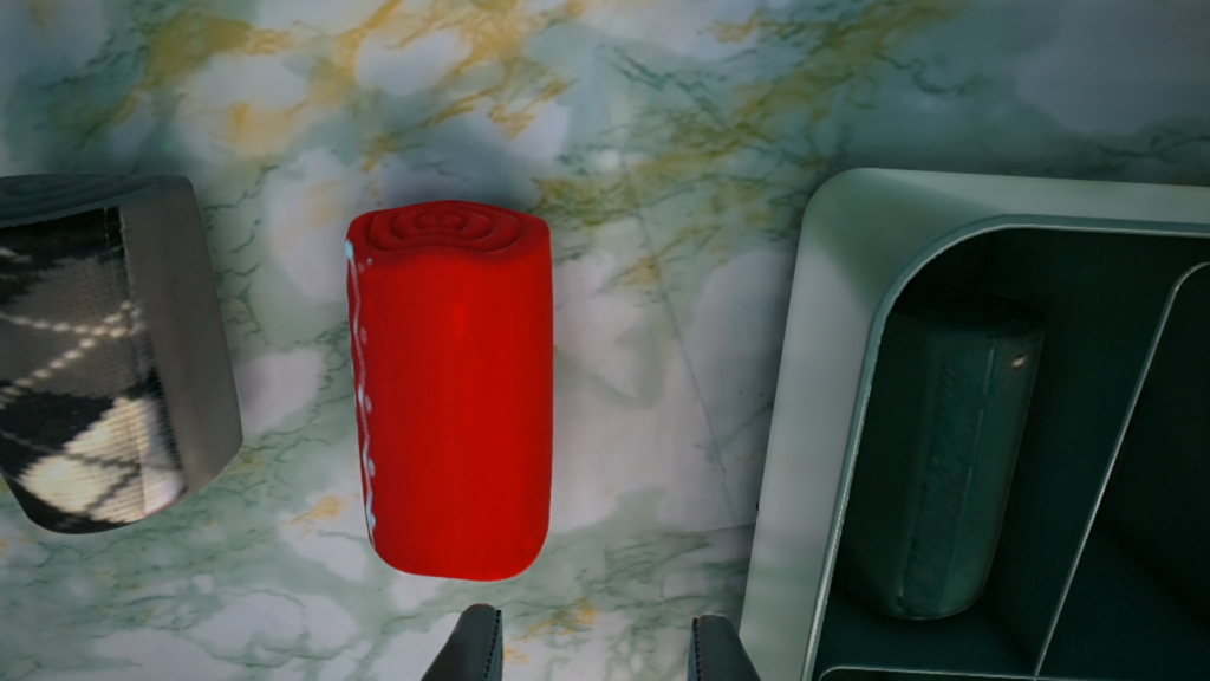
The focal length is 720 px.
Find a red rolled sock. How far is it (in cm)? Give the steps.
Location: (437, 423)
Opposite edges: (447, 199), (458, 579)
Size in pixels = √((458 - 447)² + (579 - 199)²) = 380 px
Actual size ≈ 9.8 cm
Distance from the camera = focal length · actual size / size in pixels = 720 · 9.8 / 380 = 18.6 cm
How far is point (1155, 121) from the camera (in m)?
0.196
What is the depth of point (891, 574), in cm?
18.1
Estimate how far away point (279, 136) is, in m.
0.200
